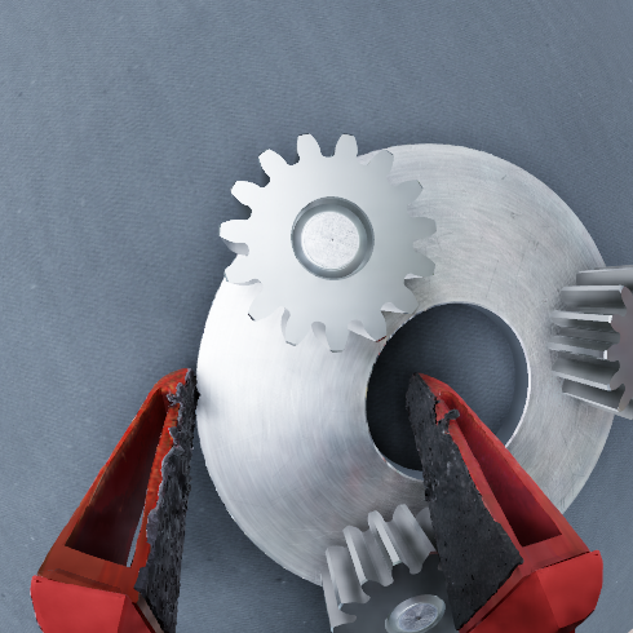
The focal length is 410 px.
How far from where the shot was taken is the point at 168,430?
7.2 centimetres

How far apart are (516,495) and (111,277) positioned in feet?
0.358

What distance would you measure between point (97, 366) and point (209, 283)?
4.0cm

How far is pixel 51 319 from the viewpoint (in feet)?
0.329

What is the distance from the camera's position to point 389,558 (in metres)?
0.084

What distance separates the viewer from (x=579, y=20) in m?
0.117

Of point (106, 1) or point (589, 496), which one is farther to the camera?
point (589, 496)

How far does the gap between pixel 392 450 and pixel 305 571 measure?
44 mm

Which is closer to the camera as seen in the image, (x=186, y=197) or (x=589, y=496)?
(x=186, y=197)

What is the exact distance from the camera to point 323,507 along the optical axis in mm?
104

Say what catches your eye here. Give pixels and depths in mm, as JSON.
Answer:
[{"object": "silver gear", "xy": [392, 259], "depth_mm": 77}]

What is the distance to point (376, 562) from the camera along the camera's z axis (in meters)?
0.091

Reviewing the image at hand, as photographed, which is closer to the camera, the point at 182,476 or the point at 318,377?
the point at 182,476

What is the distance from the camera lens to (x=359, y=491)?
10.5 cm

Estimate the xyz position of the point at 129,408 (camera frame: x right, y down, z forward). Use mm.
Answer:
(-51, 26, 104)

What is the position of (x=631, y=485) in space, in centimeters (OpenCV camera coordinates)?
(13.4, 7.1, 12.9)

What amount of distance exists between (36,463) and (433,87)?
17.0 cm

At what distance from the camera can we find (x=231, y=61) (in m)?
0.102
